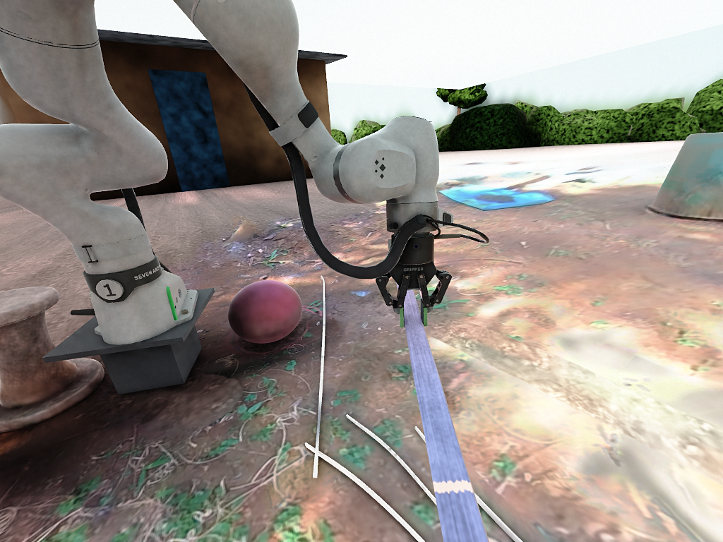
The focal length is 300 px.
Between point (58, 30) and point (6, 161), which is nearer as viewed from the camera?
point (58, 30)

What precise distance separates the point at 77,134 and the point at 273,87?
34.6 centimetres

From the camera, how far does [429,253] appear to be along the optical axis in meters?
0.51

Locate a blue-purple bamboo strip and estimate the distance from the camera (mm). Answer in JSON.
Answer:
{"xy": [461, 515], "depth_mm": 267}

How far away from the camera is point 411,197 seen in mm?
469

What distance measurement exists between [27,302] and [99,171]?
33.6 centimetres

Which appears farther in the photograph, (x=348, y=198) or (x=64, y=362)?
(x=64, y=362)

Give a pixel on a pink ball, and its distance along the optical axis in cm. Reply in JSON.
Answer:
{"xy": [260, 310], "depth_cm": 73.7}

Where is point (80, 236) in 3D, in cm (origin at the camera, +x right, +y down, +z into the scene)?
(-47.7, -5.8, 50.5)

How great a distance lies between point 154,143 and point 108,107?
0.302 ft

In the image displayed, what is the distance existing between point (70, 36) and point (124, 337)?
47.7cm

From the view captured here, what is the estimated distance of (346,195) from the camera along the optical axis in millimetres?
458

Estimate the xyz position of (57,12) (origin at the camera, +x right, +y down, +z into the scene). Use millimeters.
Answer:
(-357, -304, 349)

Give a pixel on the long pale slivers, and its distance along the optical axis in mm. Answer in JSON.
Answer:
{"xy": [368, 491], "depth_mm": 414}

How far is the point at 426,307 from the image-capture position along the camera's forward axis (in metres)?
0.55

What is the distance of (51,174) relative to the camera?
1.492 feet

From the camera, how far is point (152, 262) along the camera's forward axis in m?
0.59

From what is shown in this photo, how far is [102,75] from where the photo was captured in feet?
1.41

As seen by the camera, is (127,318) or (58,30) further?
(127,318)

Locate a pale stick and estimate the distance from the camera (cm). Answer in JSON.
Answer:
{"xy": [315, 473], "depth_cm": 43.7}

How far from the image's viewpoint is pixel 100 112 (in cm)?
44.5
